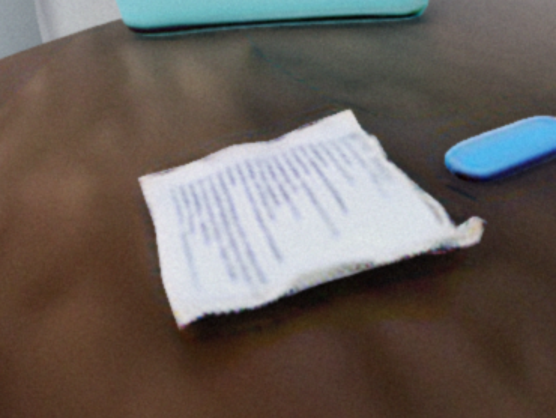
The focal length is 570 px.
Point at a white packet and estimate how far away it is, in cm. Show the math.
Location: (227, 221)
Opposite edges: (158, 251), (410, 178)
Apparent span = sqrt((410 - 158)^2 + (251 - 178)^2) = 262 px
Physical span: about 4.5 cm
Depth = focal length * physical span / apparent span = 570 * 4.5 / 262 = 9.8 cm
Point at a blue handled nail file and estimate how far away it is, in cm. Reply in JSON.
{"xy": [522, 151], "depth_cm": 11.4}
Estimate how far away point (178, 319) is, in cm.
7.7
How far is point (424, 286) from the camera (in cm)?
8.8
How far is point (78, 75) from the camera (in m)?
0.161
